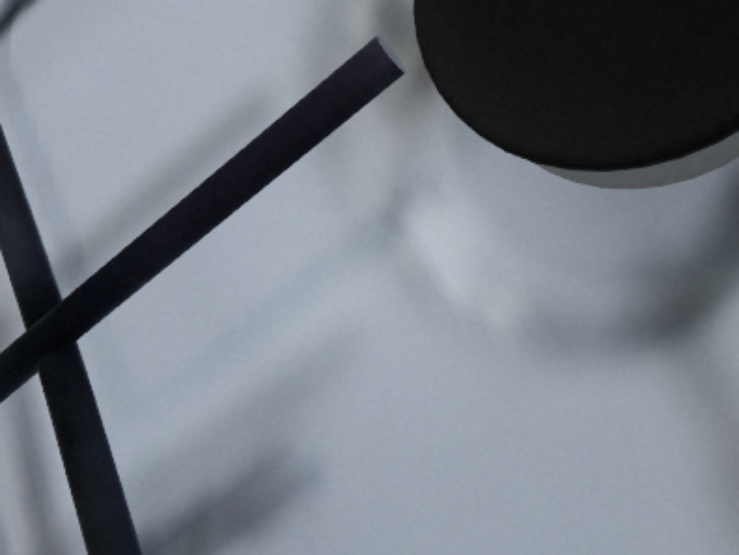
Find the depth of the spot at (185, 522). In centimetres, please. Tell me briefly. I'd estimate 13.1 cm.
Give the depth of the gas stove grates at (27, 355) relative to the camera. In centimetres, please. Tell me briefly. The camera is 12.0 cm from the gas stove grates at (27, 355).
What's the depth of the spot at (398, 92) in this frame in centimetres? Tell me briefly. About 12.0 cm from the camera.
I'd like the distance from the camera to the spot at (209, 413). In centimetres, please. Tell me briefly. 13.2 cm.
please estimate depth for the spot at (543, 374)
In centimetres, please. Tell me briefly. It's about 10.0 cm away.
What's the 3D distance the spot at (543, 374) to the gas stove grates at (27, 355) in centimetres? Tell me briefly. Close to 8.5 cm.
